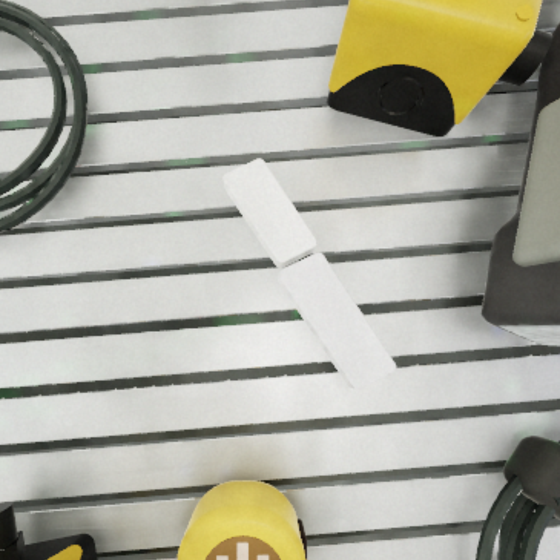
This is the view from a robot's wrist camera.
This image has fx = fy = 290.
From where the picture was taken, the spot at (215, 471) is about 13.4 cm away.
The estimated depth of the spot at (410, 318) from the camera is 16.3 cm.
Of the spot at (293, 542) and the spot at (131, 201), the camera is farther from the spot at (131, 201).
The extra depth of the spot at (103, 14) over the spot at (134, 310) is 4.4 cm.
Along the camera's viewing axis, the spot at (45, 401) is 13.7 cm out.
